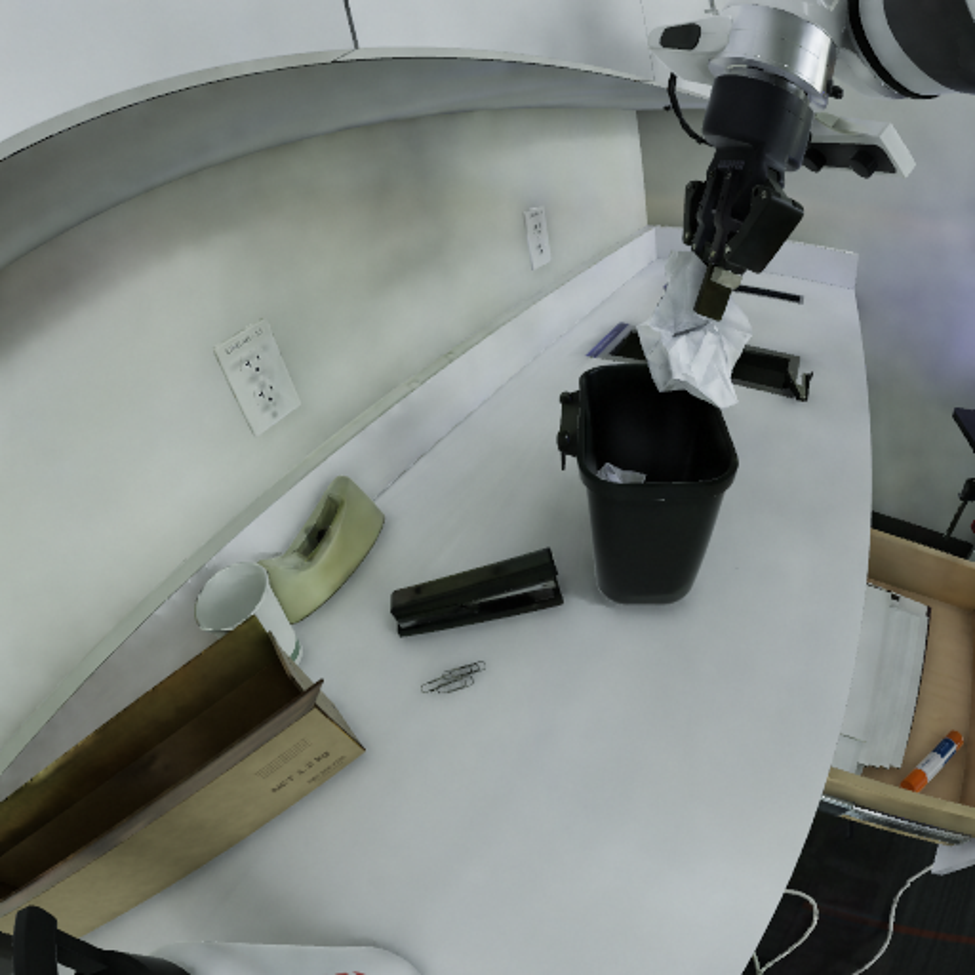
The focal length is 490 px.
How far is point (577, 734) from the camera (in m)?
0.362
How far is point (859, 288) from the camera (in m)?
0.978
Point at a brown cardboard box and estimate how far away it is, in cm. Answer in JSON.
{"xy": [191, 810], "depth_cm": 26.3}
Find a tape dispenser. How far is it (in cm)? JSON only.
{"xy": [341, 526], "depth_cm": 53.3}
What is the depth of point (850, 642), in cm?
35.4
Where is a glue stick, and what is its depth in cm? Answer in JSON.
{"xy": [951, 741], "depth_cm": 32.5}
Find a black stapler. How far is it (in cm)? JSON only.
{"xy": [465, 596], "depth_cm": 44.8}
